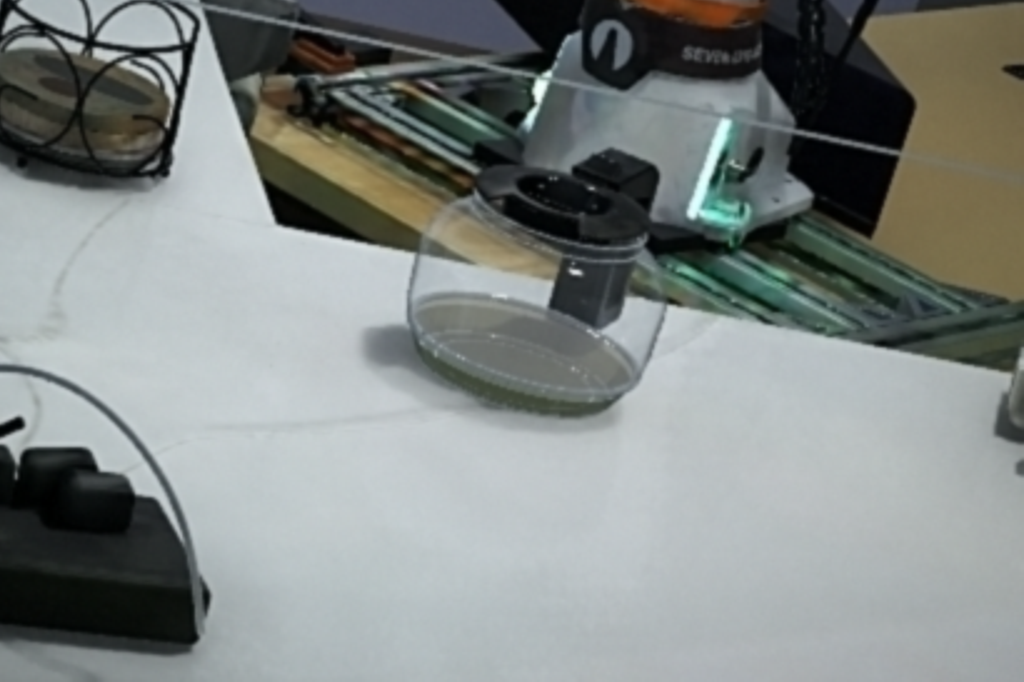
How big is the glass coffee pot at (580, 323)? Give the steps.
Real span ≈ 12.8 cm
Edge pixels: (407, 296), (663, 278)
Apparent span = √((663 - 407)² + (296 - 278)²) = 257 px
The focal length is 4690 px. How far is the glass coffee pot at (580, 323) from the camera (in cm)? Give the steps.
Distance from the camera = focal length · real span / apparent span = 4690 · 12.8 / 257 = 233.6 cm
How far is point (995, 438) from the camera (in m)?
2.470
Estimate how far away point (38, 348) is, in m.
2.244
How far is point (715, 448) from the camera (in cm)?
234.9
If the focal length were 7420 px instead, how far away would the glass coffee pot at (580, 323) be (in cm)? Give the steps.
Distance from the camera = focal length · real span / apparent span = 7420 · 12.8 / 257 = 369.6 cm
